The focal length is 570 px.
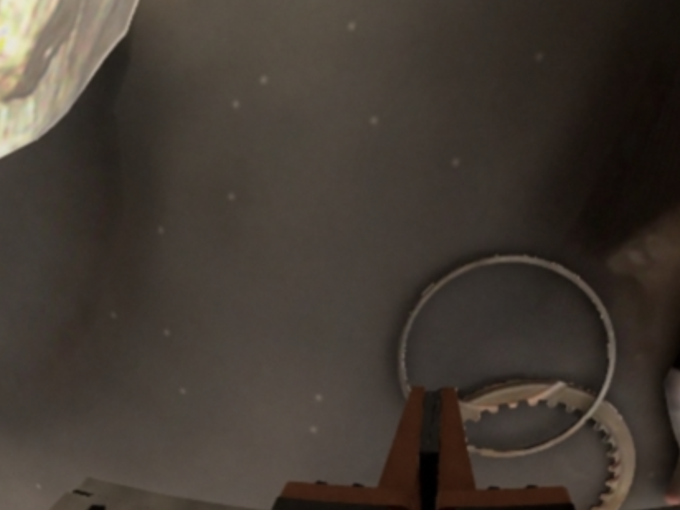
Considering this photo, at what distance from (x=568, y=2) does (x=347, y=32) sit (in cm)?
9.5

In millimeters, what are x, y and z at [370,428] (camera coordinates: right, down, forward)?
(12, 83, 262)

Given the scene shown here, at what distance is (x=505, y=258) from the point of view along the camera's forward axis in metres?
0.230

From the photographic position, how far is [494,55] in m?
0.215

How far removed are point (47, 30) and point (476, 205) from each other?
0.583 ft

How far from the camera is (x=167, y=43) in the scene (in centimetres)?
24.0

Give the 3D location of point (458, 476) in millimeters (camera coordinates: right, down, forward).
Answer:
(25, 52, 122)

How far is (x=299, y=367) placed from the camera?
0.858 feet

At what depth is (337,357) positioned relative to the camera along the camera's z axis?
25.7 centimetres

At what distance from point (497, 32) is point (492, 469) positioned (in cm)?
20.3

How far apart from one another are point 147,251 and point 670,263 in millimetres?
242

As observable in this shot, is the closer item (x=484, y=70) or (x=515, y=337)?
(x=484, y=70)

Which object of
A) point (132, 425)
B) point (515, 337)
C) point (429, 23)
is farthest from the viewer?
point (132, 425)

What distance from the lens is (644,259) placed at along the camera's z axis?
0.726 ft

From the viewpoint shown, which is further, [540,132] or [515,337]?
[515,337]

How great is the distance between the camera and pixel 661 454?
240 millimetres

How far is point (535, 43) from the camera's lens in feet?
0.690
